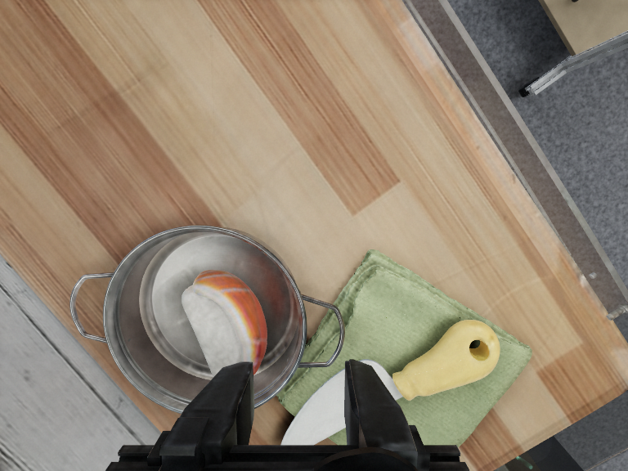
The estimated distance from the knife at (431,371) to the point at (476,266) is 2.4 in.
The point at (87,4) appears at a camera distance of 7.0 in.
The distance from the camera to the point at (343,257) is 7.7 in.
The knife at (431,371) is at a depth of 7.2 in.
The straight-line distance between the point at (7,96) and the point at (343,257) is 7.6 in.
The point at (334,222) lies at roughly 7.6 in from the camera.
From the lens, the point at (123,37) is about 7.1 in away.
